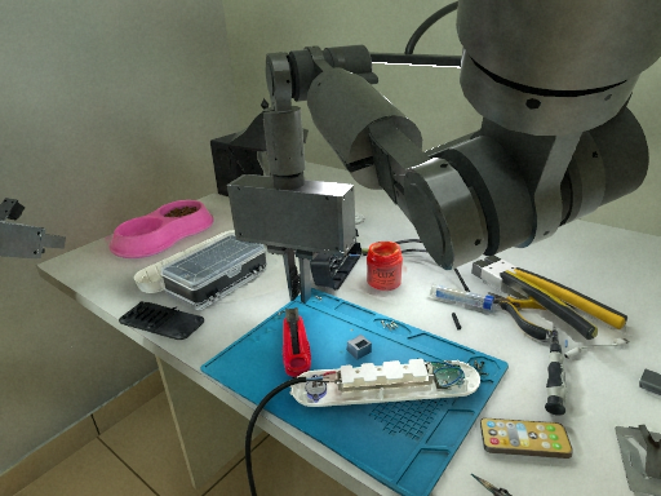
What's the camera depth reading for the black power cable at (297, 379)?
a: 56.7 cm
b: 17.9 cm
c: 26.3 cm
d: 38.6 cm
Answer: a
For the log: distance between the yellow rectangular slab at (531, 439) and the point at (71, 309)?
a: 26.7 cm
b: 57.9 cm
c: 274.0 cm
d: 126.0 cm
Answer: d
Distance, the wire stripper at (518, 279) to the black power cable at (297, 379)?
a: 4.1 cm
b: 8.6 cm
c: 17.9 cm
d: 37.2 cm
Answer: d
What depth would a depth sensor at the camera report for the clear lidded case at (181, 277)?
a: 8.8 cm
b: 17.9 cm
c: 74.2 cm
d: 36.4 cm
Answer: c
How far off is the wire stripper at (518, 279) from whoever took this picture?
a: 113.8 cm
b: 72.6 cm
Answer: b
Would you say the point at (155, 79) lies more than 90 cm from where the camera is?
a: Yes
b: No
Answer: a
